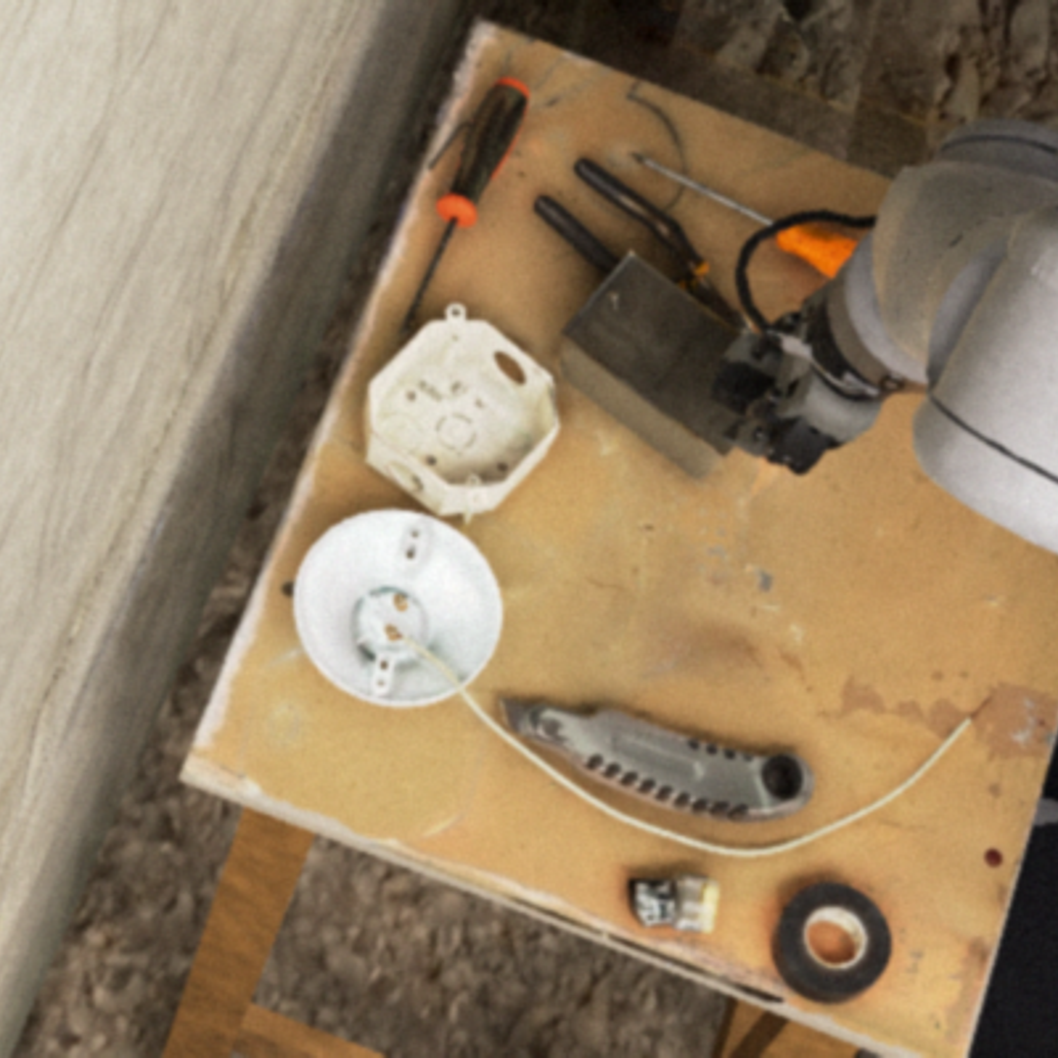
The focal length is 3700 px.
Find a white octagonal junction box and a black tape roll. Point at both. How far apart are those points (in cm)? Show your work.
White octagonal junction box: pixel (429, 413), depth ≈ 195.0 cm
Black tape roll: pixel (808, 974), depth ≈ 183.9 cm
Offset across the image ≈ 34.0 cm
Depth offset = 195.0 - 183.9 = 11.1 cm
Distance = sqrt(offset across the image^2 + depth offset^2) = sqrt(34.0^2 + 11.1^2) = 35.8 cm
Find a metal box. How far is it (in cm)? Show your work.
Pixel: (636, 421)
Edge pixels: (558, 355), (711, 472)
Size in pixels = sqrt((711 - 558)^2 + (472 - 355)^2) = 193 px
Physical size ≈ 10.2 cm
Depth = focal length * physical size / size in pixels = 3700 * 10.2 / 193 = 195.5 cm
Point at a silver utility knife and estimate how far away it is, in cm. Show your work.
Pixel: (625, 739)
Edge pixels: (508, 727), (809, 801)
Size in pixels = sqrt((809 - 508)^2 + (801 - 727)^2) = 310 px
Physical size ≈ 15.8 cm
Depth = focal length * physical size / size in pixels = 3700 * 15.8 / 310 = 188.6 cm
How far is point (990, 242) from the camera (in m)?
1.397
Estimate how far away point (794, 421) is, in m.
1.784
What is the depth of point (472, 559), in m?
1.883
